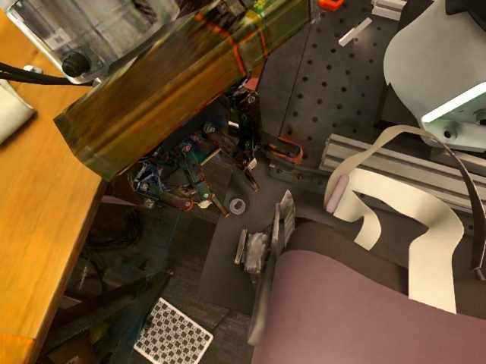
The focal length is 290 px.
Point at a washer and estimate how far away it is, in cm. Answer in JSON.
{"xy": [236, 211], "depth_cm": 34.3}
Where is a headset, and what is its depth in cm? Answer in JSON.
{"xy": [386, 312], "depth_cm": 14.7}
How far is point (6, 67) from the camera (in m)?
0.182
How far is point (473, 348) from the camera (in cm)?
14.2
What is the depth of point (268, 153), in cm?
33.2
